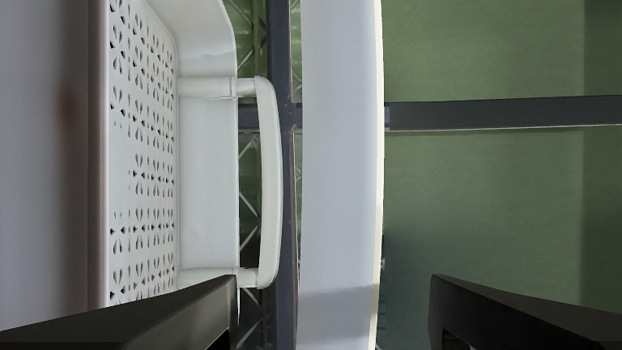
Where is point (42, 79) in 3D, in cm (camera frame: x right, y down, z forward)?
(-8.6, -3.1, 20.1)

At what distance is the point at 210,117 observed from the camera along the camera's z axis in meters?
0.565

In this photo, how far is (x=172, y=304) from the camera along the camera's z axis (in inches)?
3.76

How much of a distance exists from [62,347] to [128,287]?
34.9 cm

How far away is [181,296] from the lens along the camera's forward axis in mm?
104

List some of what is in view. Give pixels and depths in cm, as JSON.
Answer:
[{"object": "white plastic handle", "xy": [334, 142], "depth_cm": 13.5}]

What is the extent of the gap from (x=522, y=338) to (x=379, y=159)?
5.8 cm

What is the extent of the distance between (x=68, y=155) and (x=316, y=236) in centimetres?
10.3

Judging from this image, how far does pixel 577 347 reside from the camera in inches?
2.81

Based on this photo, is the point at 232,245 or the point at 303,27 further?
the point at 232,245

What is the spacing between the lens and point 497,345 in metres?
0.097

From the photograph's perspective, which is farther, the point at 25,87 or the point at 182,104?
the point at 182,104

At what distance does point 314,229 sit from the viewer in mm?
134

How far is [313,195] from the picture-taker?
0.134 m

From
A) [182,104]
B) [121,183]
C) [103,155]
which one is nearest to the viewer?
[103,155]

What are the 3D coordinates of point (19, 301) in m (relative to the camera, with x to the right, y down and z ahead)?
(-0.092, 0.040, 0.199)

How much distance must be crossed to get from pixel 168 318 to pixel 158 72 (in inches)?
17.04

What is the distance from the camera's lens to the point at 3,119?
0.203 meters
